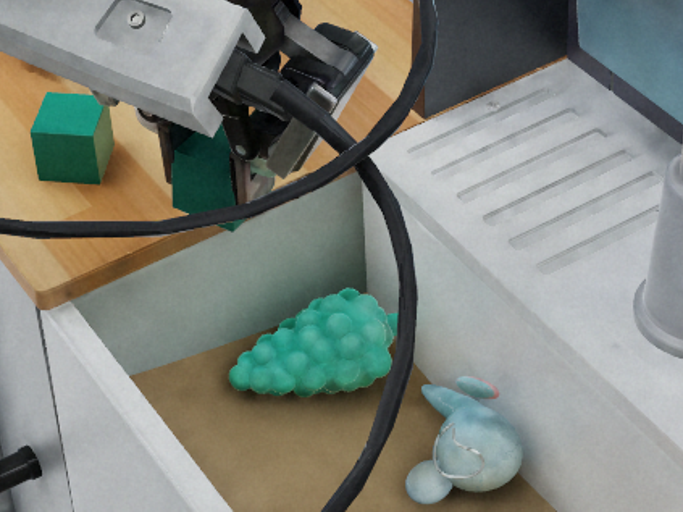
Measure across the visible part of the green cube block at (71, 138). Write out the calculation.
True span ≈ 4.0 cm
Edge pixels: (69, 182), (75, 93)
Apparent span = sqrt((75 - 69)^2 + (182 - 93)^2) = 89 px
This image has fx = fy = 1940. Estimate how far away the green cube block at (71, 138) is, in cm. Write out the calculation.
Distance from the camera = focal length * true span / apparent span = 1940 * 4.0 / 89 = 87.2 cm
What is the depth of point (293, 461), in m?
0.856
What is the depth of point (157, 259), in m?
0.848
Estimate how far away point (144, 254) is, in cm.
84.3
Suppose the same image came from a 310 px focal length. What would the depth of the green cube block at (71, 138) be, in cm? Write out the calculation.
Distance from the camera = focal length * true span / apparent span = 310 * 4.0 / 89 = 13.9 cm
